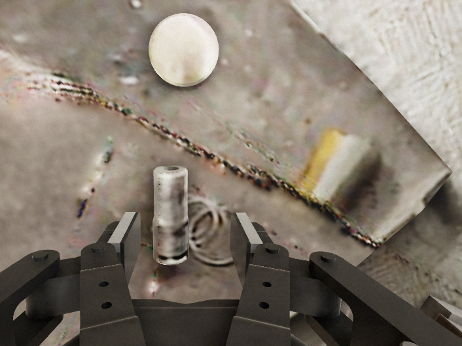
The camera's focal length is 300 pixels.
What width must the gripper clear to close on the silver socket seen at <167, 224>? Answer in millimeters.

20 millimeters

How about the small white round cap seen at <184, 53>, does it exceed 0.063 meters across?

no

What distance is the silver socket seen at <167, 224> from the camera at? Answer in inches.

7.0 inches

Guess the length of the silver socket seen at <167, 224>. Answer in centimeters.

6.1 centimeters

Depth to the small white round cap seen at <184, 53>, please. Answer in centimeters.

17.0 centimeters

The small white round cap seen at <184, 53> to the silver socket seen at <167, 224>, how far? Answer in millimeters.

100 millimeters

